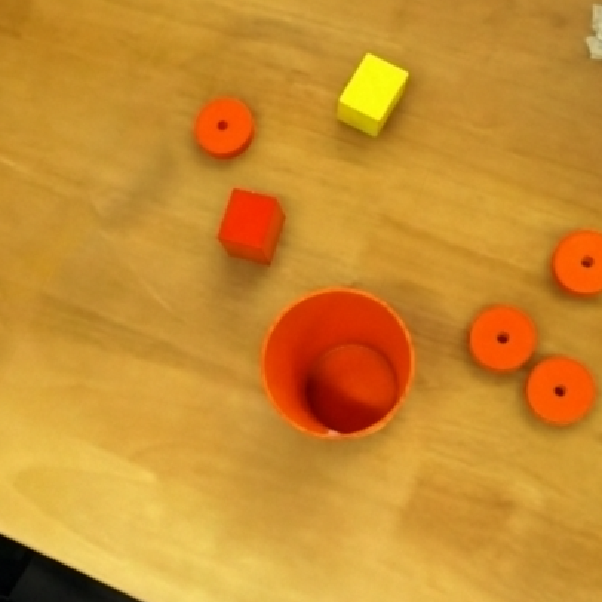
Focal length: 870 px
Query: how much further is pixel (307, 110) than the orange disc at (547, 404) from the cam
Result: 8.0 centimeters
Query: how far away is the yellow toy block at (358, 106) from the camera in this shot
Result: 52.7 centimeters
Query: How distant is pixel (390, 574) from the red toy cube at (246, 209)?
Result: 22.6 centimeters
